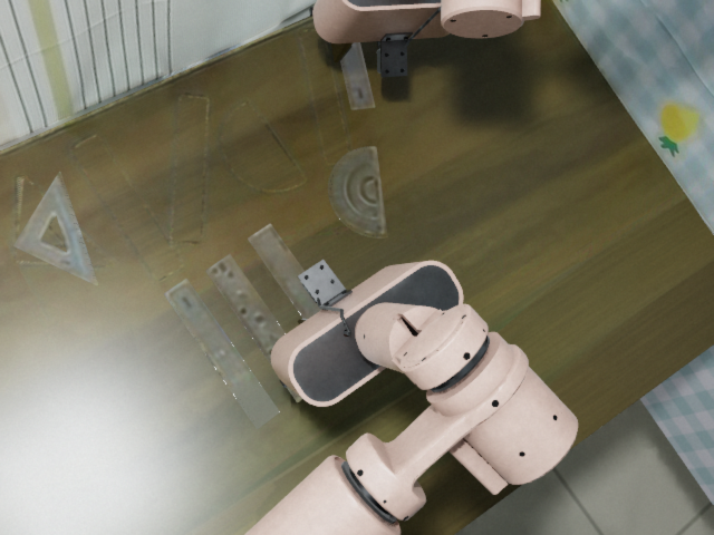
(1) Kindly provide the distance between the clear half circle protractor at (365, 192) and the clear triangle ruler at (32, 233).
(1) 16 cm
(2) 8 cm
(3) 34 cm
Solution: 3
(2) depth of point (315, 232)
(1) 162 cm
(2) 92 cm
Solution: 2
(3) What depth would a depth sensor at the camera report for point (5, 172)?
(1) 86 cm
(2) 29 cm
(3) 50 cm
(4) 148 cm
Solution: 1
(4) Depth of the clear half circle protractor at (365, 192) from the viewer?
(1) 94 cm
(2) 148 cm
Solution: 1
